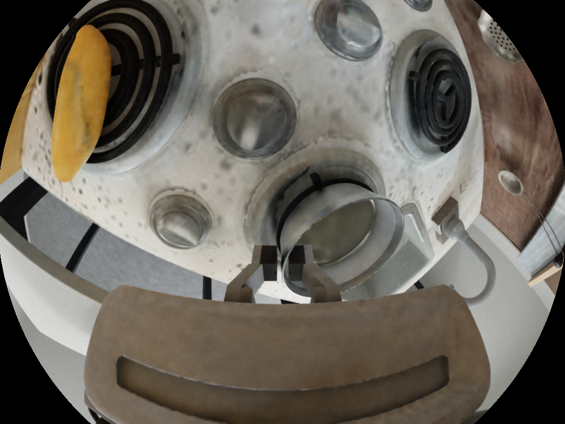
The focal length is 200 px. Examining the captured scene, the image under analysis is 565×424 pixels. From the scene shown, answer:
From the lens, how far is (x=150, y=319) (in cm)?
6.6

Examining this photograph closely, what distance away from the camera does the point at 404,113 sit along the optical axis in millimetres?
118

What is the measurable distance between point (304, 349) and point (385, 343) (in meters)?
0.034

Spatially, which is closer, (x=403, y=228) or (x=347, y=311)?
(x=347, y=311)

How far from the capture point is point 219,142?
0.352ft

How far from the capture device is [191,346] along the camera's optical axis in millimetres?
60

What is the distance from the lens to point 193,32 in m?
0.064

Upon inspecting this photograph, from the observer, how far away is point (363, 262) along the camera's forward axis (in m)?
0.159

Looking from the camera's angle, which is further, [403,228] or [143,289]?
[403,228]

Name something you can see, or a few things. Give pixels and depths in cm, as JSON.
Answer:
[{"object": "yellow banana", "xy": [89, 114], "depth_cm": 4.8}, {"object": "ladle", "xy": [502, 179], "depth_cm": 15.2}]

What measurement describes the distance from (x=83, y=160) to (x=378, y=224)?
0.204 meters

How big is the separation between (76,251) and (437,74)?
1150 millimetres

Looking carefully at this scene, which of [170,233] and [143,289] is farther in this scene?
[170,233]

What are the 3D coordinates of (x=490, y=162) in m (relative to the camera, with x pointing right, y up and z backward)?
(0.329, 0.078, -0.177)

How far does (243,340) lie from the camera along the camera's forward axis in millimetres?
65

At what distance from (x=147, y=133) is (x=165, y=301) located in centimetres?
9.3

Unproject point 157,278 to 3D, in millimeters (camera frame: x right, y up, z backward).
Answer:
(-869, -463, -1125)

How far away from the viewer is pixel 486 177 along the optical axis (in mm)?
207
